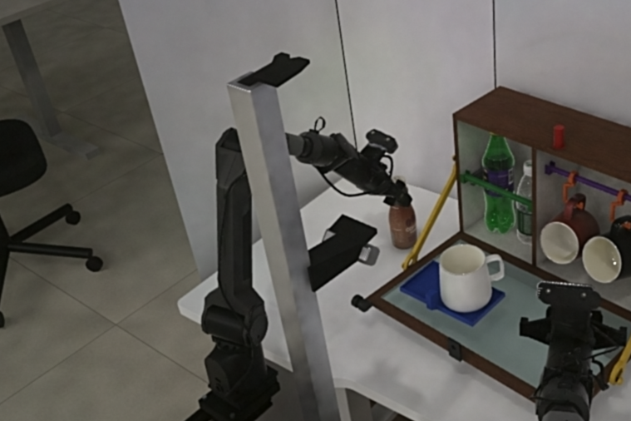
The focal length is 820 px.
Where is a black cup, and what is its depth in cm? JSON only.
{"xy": [621, 245], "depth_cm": 140.6}
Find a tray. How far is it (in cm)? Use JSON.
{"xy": [429, 288], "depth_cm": 154.6}
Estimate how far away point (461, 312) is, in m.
1.483
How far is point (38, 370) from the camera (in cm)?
255.8
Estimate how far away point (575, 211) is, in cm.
150.1
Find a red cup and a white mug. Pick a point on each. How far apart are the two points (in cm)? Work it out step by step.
Red cup: at (564, 242), depth: about 156.3 cm
White mug: at (473, 291), depth: about 145.2 cm
Gap in the image plane: about 19.9 cm
Depth gap = 156.3 - 145.2 = 11.1 cm
Straight-line distance = sqrt(gap in the image plane^2 + depth gap^2) = sqrt(19.9^2 + 11.1^2) = 22.8 cm
